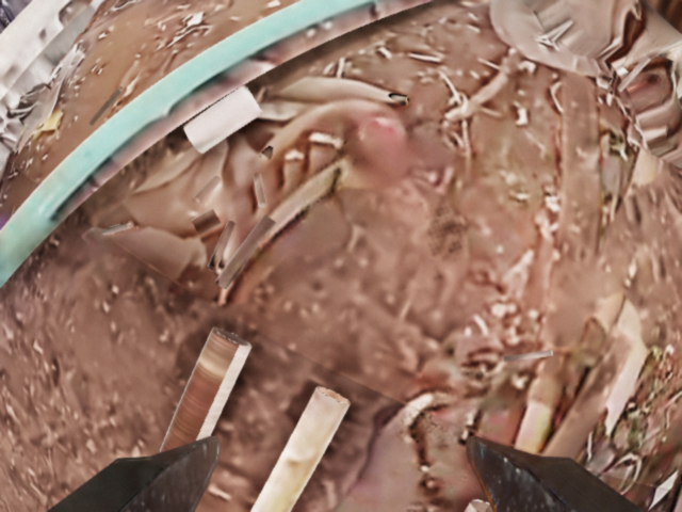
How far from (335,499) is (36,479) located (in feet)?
0.814

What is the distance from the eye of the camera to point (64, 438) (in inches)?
6.58

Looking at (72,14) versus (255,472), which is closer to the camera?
(255,472)

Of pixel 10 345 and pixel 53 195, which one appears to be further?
pixel 10 345

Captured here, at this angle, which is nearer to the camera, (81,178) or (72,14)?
(81,178)

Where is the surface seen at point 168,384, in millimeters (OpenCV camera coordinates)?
(-99, 74, 172)

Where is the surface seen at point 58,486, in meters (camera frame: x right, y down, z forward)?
(-0.215, 0.176, 0.158)

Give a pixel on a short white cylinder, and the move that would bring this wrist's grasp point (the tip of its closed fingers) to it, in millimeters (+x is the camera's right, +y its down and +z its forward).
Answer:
(209, 122), offset (-74, -130, 83)

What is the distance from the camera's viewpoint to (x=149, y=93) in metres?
0.161

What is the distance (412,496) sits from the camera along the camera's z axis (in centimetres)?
15.0

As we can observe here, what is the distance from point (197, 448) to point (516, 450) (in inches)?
3.05

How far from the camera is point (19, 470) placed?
0.528ft

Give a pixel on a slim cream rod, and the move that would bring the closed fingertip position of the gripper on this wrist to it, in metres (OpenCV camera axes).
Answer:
(315, 433), offset (-0.012, 0.026, 0.054)

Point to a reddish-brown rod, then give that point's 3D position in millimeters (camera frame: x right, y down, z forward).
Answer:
(189, 428), at (-75, 85, 145)

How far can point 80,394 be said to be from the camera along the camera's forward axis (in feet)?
0.571

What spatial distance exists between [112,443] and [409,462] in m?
0.183

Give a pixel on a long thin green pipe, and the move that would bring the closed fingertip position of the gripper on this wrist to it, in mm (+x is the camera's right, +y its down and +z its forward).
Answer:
(34, 214), offset (-201, -83, 73)

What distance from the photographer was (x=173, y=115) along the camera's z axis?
17.0cm

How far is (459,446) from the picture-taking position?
0.154 metres

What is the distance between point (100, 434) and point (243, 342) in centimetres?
12.8

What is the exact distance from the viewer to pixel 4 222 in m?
0.213
